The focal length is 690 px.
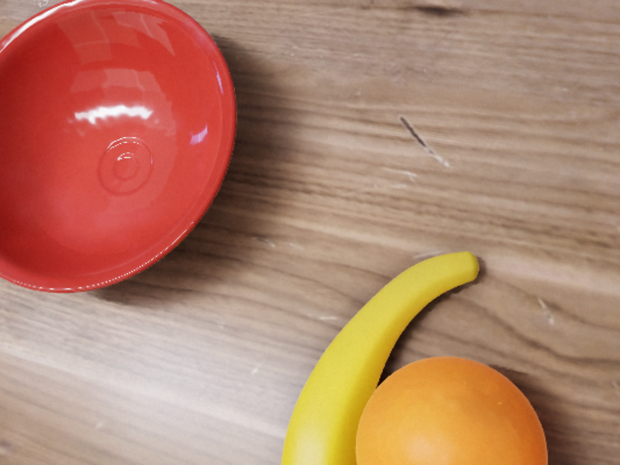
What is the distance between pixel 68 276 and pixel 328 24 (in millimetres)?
201

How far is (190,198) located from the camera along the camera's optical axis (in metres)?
0.365

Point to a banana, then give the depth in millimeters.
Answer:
(333, 388), 312 millimeters

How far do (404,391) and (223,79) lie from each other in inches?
6.78

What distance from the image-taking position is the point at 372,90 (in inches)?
14.94

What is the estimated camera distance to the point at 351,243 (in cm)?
35.9

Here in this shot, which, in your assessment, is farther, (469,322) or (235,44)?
(235,44)

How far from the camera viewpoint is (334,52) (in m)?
0.390

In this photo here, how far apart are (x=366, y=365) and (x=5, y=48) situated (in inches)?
10.19

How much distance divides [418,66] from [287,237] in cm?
11.8

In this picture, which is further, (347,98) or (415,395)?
(347,98)

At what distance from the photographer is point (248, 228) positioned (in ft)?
1.224

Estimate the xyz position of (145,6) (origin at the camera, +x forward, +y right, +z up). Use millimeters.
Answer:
(360, -87, 119)

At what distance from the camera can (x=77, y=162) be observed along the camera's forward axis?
398 mm

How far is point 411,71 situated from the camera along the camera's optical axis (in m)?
0.378

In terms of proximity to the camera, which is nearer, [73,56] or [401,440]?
[401,440]

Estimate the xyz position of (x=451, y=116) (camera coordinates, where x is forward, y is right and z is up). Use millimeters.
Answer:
(366, 75, 61)

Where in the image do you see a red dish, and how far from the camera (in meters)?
(139, 128), 0.396 meters

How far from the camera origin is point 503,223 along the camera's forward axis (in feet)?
1.134
